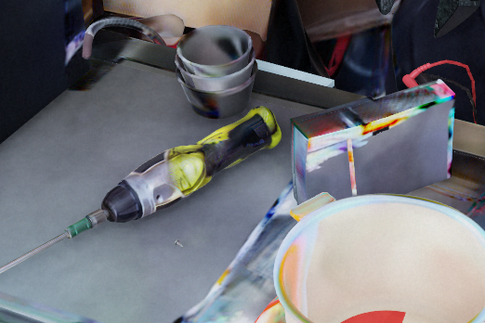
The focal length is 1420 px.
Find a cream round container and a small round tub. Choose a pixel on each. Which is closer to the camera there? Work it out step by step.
Cream round container: pixel (444, 311), depth ≈ 129.7 cm
Small round tub: pixel (215, 41), depth ≈ 160.3 cm
Comparison: 129.7 < 160.3
Closer: cream round container
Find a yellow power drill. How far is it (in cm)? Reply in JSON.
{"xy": [223, 144], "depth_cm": 146.4}
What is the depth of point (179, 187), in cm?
142.6
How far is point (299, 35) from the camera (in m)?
1.895
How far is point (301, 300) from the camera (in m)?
1.264
